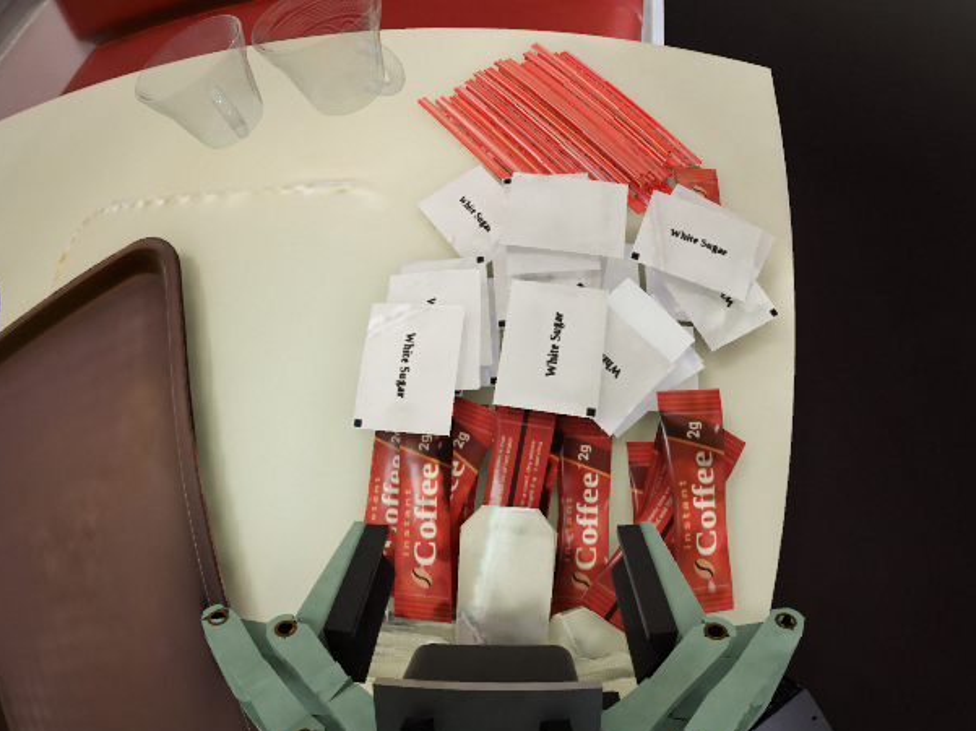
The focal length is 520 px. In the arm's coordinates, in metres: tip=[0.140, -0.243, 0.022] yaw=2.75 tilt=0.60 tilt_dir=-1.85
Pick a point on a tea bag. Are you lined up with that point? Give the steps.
Tea bag: pixel (512, 577)
Going straight down, the gripper lands at: (509, 530)
Error right in the picture ~ 0.002 m
Error up in the picture ~ -0.020 m
Picture right, in the arm's axes = (cos(yaw), sin(yaw)) = (cos(2.75), sin(2.75)) = (-0.924, 0.382)
Picture up, in the arm's axes = (-sin(yaw), cos(yaw)) = (-0.382, -0.924)
Move = error right * picture right + error up * picture up = 0.002 * (-0.924, 0.382) + (-0.020) * (-0.382, -0.924) = (0.006, 0.019) m
Target = tip + move = (0.140, -0.243) + (0.006, 0.019) = (0.146, -0.224) m
Length of the move = sqrt(0.006**2 + 0.019**2) = 0.01992 m
Lined up (within 0.02 m)? 0.01992 < 0.02, so yes
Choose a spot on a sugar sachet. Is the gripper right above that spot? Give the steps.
Sugar sachet: pixel (405, 387)
Going straight down, the gripper lands at: (509, 530)
Error right in the picture ~ -0.044 m
Error up in the picture ~ 0.059 m
Picture right, in the arm's axes = (cos(yaw), sin(yaw)) = (cos(2.75), sin(2.75)) = (-0.924, 0.382)
Picture up, in the arm's axes = (-sin(yaw), cos(yaw)) = (-0.382, -0.924)
Move = error right * picture right + error up * picture up = -0.044 * (-0.924, 0.382) + 0.059 * (-0.382, -0.924) = (0.018, -0.071) m
Target = tip + move = (0.140, -0.243) + (0.018, -0.071) = (0.158, -0.314) m
Length of the move = sqrt(0.018**2 + (-0.071)**2) = 0.073 m
Lined up (within 0.02 m)? 0.073 >= 0.02, so no
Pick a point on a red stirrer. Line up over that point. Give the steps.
Red stirrer: pixel (564, 160)
Going straight down, the gripper lands at: (509, 530)
Error right in the picture ~ 0.029 m
Error up in the picture ~ 0.197 m
Picture right, in the arm's axes = (cos(yaw), sin(yaw)) = (cos(2.75), sin(2.75)) = (-0.924, 0.382)
Picture up, in the arm's axes = (-sin(yaw), cos(yaw)) = (-0.382, -0.924)
Move = error right * picture right + error up * picture up = 0.029 * (-0.924, 0.382) + 0.197 * (-0.382, -0.924) = (-0.102, -0.171) m
Target = tip + move = (0.140, -0.243) + (-0.102, -0.171) = (0.038, -0.414) m
Length of the move = sqrt((-0.102)**2 + (-0.171)**2) = 0.199 m
Lined up before moving (within 0.02 m)? 0.199 >= 0.02, so no
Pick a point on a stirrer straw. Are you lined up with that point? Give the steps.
Stirrer straw: pixel (570, 96)
Going straight down, the gripper lands at: (509, 530)
Error right in the picture ~ 0.036 m
Error up in the picture ~ 0.252 m
Picture right, in the arm's axes = (cos(yaw), sin(yaw)) = (cos(2.75), sin(2.75)) = (-0.924, 0.382)
Picture up, in the arm's axes = (-sin(yaw), cos(yaw)) = (-0.382, -0.924)
Move = error right * picture right + error up * picture up = 0.036 * (-0.924, 0.382) + 0.252 * (-0.382, -0.924) = (-0.130, -0.219) m
Target = tip + move = (0.140, -0.243) + (-0.130, -0.219) = (0.010, -0.462) m
Length of the move = sqrt((-0.130)**2 + (-0.219)**2) = 0.255 m
Lined up (within 0.02 m)? 0.255 >= 0.02, so no
